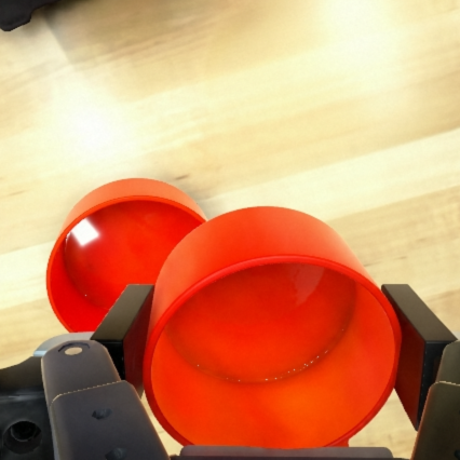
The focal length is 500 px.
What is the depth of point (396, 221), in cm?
24.6
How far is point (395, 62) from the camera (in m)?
0.23
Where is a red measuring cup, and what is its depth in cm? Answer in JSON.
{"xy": [282, 283], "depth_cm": 14.4}
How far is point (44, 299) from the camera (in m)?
0.25
